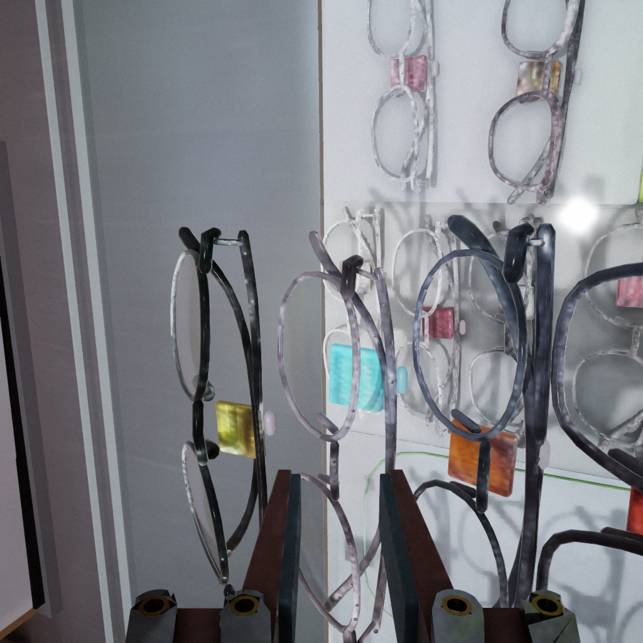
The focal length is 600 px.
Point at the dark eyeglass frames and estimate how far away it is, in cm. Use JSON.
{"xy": [469, 346], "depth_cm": 17.3}
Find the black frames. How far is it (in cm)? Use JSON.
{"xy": [243, 417], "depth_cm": 23.1}
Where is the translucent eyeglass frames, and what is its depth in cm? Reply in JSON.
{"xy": [353, 375], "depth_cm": 18.1}
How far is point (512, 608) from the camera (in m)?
0.13
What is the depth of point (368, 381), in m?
0.21
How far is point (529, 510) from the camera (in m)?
0.19
